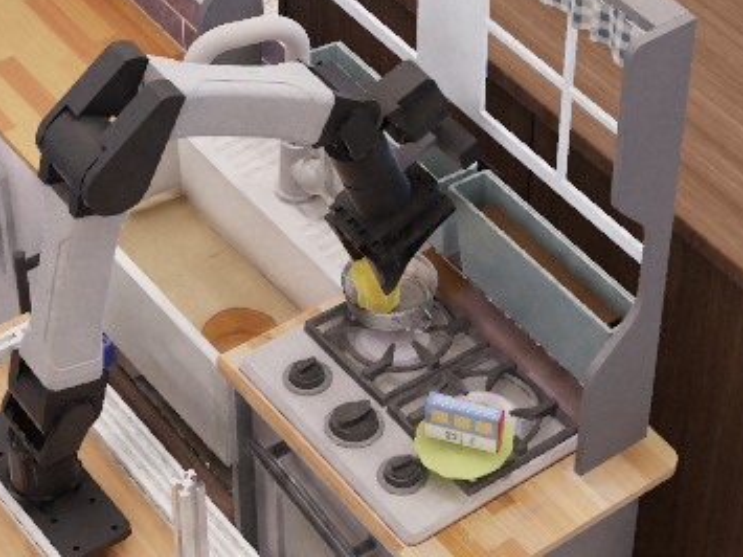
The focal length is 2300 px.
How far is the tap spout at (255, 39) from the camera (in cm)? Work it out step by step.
Actual size ≈ 11.3 cm
Edges: (199, 39), (307, 39)
Size in the image = 307 − 199 = 108 px
Distance from the camera = focal length × actual size ÷ size in the image = 2300 × 11.3 ÷ 108 = 240.6 cm
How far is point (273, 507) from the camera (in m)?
2.43
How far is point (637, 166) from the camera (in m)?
1.99
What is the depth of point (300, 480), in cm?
232.6
